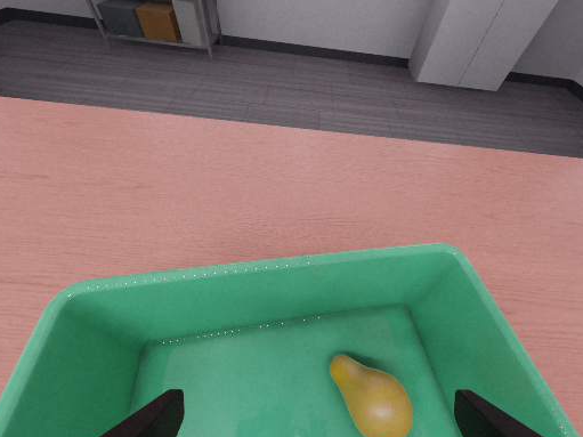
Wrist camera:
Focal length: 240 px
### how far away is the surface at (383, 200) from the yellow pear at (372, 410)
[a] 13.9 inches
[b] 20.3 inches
[a] 13.9 inches

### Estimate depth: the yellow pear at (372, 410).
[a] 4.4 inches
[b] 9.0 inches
[b] 9.0 inches

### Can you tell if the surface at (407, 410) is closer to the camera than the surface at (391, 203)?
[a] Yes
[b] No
[a] Yes

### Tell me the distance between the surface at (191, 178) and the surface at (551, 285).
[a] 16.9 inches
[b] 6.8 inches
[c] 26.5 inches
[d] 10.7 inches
[c] 26.5 inches

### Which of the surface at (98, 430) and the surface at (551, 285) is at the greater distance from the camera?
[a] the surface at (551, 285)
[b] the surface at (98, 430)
[a] the surface at (551, 285)

